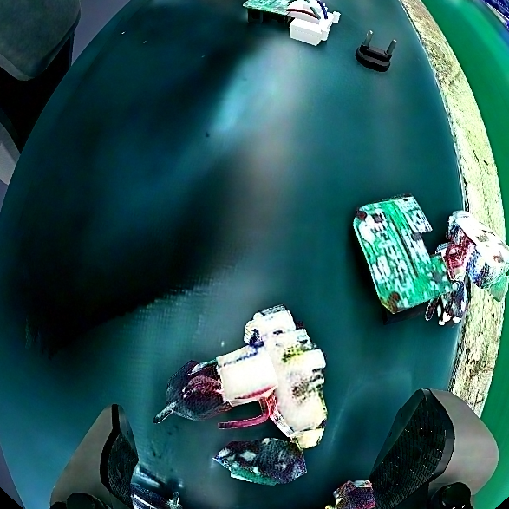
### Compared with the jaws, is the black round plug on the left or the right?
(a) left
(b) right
b

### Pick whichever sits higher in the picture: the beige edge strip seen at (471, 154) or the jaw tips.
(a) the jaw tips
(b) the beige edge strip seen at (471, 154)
b

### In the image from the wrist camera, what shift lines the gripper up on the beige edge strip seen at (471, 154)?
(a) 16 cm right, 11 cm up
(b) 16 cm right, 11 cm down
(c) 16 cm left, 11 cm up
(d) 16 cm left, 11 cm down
a

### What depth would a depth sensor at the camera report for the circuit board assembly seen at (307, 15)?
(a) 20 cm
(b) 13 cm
b

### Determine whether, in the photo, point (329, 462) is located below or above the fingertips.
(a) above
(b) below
b

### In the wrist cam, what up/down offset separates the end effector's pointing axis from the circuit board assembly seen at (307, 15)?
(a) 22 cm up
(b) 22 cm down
a

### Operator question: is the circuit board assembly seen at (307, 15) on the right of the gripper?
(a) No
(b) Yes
b

